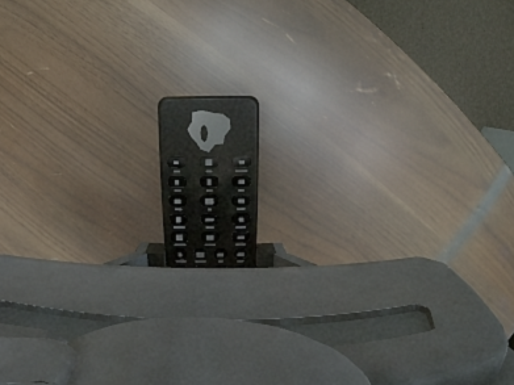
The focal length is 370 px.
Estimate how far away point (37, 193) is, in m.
0.325
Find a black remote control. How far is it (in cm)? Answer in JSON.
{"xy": [205, 138], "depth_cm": 16.7}
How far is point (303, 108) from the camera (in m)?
0.315
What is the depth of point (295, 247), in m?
0.331
